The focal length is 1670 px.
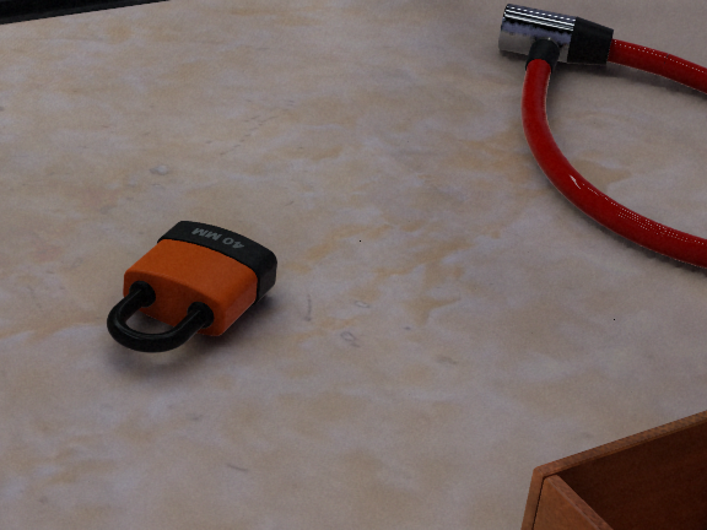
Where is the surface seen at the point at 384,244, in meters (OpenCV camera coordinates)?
(0.013, -0.009, 0.715)

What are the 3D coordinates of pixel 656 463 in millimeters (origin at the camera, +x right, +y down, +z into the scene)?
(97, 63, 532)

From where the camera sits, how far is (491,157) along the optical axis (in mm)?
792

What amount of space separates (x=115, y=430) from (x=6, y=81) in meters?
0.272

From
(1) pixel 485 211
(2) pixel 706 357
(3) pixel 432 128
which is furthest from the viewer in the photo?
(3) pixel 432 128

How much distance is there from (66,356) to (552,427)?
0.600 ft

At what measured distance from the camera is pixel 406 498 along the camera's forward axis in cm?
57.5

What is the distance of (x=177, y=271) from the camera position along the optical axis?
639 millimetres

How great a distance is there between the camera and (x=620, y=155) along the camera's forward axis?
808 millimetres

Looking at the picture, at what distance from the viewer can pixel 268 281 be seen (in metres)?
0.661

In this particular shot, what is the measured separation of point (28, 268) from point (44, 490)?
136 millimetres

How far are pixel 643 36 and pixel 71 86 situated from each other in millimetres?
327

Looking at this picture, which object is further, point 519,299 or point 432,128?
point 432,128

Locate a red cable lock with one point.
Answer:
(532,22)

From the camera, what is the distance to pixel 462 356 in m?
0.651

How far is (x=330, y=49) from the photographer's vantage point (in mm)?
874

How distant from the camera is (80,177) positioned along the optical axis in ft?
2.413

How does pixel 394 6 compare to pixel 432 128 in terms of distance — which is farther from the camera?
pixel 394 6
